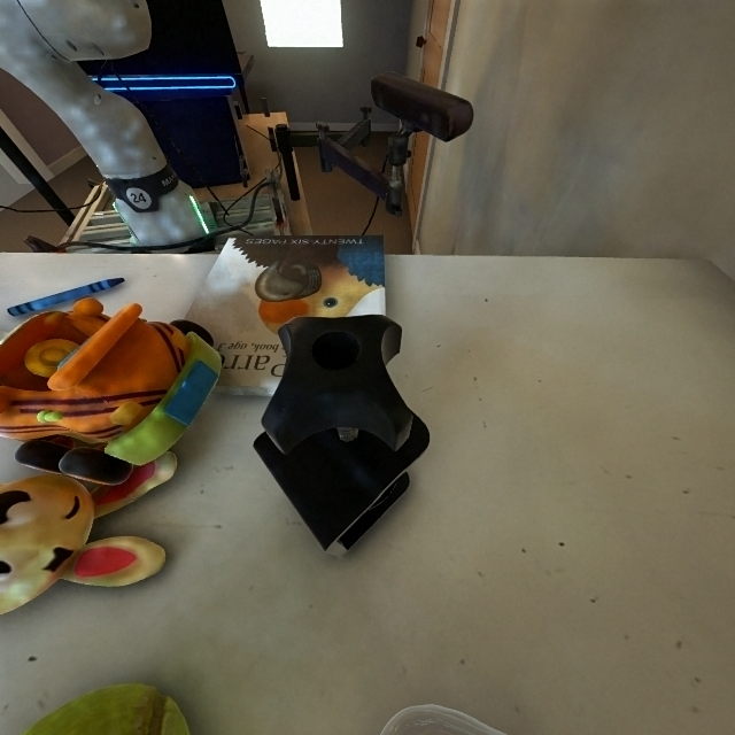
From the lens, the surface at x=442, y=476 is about 7 inches away.
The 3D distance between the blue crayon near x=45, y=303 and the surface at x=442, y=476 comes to 14 inches.
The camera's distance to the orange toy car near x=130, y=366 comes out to 5 inches.
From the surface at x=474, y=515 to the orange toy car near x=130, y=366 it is 7 inches.
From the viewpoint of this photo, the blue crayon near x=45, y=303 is 10 inches away.
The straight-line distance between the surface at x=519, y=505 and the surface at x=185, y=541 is 7 inches.
